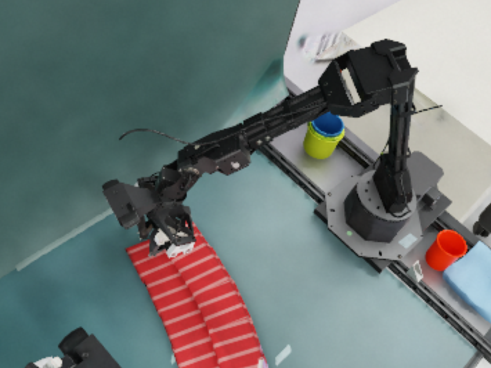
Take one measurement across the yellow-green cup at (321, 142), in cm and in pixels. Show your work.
Actual size ≈ 7.4 cm
Edge pixels: (304, 137), (336, 147)
Size in the image = √((336 − 304)² + (147 − 137)²) = 34 px
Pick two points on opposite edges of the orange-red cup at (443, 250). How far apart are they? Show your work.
Actual size ≈ 8.6 cm
Edge pixels: (429, 265), (459, 235)
Size in the image = √((459 − 429)² + (265 − 235)²) = 42 px
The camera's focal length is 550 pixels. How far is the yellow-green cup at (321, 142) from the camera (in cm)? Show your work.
Depth = focal length × actual size / size in the image = 550 × 7.4 / 34 = 119.7 cm
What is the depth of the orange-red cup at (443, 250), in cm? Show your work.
Depth = focal length × actual size / size in the image = 550 × 8.6 / 42 = 112.6 cm
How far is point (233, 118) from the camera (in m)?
1.206
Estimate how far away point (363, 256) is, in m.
1.073
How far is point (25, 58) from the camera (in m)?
0.736
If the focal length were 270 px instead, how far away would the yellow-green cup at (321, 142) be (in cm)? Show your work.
Depth = focal length × actual size / size in the image = 270 × 7.4 / 34 = 58.8 cm
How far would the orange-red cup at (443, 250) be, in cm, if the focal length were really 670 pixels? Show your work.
Depth = focal length × actual size / size in the image = 670 × 8.6 / 42 = 137.2 cm
